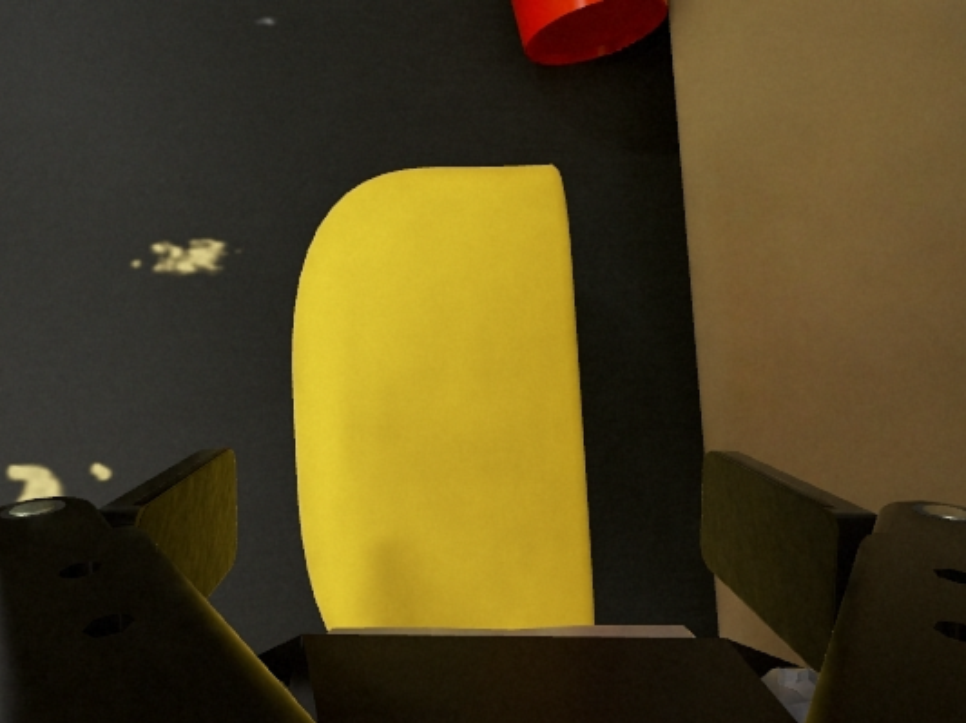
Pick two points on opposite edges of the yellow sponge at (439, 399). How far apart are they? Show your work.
Physical span ≈ 7.9 cm
Endpoints: (293, 409), (579, 391)
Span in the image = sqrt((579 - 293)^2 + (409 - 391)^2) = 287 px
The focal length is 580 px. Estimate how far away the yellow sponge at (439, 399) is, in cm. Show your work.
Distance = focal length * physical span / span in the image = 580 * 7.9 / 287 = 16.0 cm
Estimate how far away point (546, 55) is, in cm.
24.4
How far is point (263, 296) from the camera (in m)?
0.228
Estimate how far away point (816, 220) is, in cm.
18.5
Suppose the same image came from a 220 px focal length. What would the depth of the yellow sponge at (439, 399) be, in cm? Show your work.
Distance = focal length * physical span / span in the image = 220 * 7.9 / 287 = 6.1 cm
